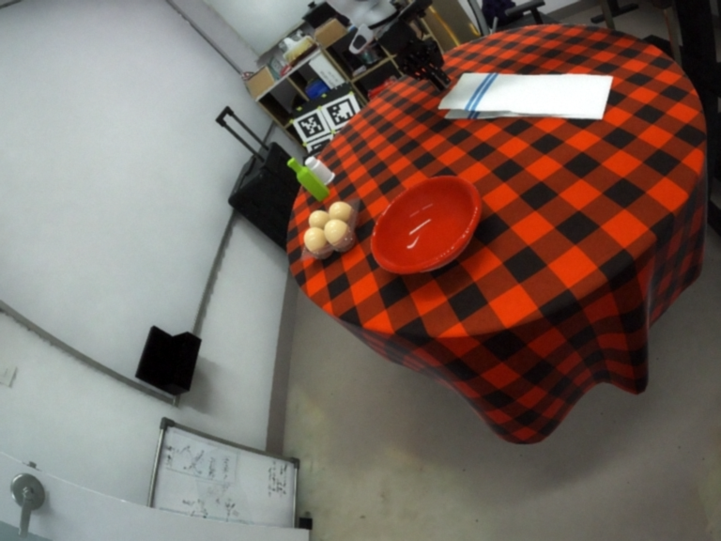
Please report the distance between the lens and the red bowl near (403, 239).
0.501m
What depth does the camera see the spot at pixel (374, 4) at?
0.525m
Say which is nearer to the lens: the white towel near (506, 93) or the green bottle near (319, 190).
The white towel
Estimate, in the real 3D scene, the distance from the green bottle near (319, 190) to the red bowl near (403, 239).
0.316m
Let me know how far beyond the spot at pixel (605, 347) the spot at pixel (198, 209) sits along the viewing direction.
1.154m
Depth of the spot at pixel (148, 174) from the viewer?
1.325m
